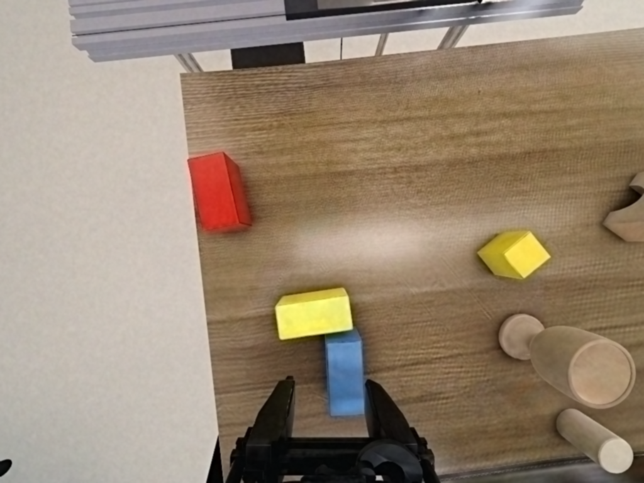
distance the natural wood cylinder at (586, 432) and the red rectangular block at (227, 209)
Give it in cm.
36.0 cm
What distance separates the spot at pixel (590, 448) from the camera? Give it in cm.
17.2 cm
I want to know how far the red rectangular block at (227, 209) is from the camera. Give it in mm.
165 mm
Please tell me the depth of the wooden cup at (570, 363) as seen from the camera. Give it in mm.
140 mm
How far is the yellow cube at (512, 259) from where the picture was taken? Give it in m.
0.169 m
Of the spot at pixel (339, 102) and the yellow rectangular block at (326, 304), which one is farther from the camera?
the spot at pixel (339, 102)
